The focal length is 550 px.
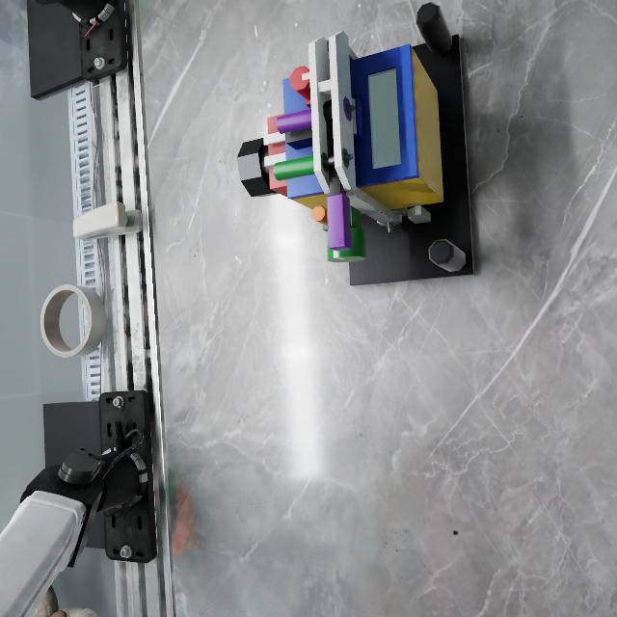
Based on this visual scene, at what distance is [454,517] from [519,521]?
5.7cm

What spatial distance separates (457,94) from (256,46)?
0.249 meters

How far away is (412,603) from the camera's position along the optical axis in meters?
0.525

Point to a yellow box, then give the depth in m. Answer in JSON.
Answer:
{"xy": [428, 107], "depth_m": 0.459}

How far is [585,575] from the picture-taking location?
462mm

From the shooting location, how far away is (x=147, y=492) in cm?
64.6

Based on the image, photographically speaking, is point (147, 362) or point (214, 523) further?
point (147, 362)

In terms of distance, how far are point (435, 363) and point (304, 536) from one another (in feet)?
0.759

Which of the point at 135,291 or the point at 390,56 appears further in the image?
the point at 135,291

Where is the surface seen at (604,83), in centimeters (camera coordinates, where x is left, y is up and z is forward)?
(-25.5, 19.4, 47.2)

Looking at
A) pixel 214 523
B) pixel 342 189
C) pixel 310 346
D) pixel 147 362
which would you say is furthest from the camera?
pixel 147 362

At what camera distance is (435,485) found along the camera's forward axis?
0.520 meters

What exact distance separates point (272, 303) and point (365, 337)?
11.6cm

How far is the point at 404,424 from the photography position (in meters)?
0.536

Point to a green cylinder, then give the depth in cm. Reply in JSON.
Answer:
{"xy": [285, 168], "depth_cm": 41.1}

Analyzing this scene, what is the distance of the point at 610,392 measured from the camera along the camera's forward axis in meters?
0.460

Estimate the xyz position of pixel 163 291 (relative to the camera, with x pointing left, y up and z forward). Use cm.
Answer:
(17.8, 2.1, 67.4)

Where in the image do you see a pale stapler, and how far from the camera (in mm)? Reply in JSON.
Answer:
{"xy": [94, 226], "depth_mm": 666}

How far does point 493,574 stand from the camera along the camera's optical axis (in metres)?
0.494

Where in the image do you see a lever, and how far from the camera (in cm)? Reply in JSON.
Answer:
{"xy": [342, 223], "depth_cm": 39.7}

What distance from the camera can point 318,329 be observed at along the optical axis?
1.904ft
